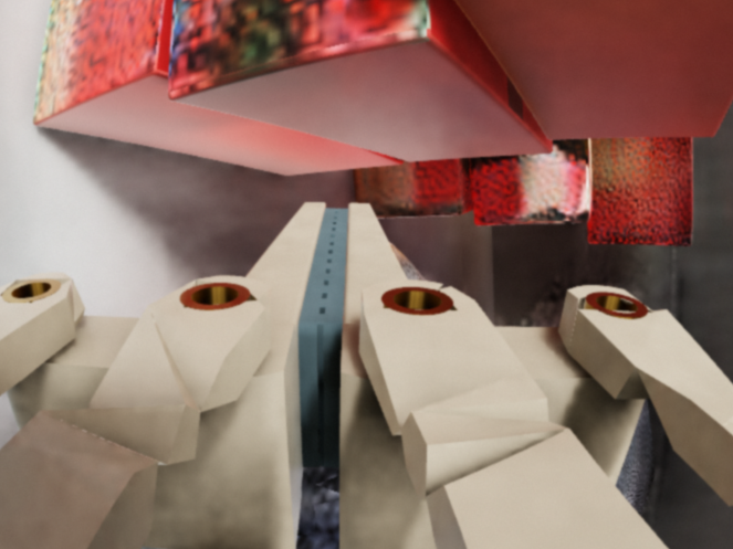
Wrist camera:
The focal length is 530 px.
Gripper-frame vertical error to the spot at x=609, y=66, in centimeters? Go 4.0 centimeters up.
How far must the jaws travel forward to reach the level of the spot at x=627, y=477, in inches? It's 5.3 inches.
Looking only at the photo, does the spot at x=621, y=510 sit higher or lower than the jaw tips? In the photo, the spot at x=621, y=510 appears lower than the jaw tips.
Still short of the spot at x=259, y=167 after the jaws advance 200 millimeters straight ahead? no
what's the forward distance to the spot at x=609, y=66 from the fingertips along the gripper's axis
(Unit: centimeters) Looks like 0.7 centimeters.
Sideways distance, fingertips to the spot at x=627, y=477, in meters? Best guess: 0.181 meters to the right.
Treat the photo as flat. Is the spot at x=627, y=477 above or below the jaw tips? In the photo, the spot at x=627, y=477 is below the jaw tips.
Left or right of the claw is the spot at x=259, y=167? Going by the photo, left.
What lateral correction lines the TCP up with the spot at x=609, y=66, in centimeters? It comes to 5.8 centimeters to the right.
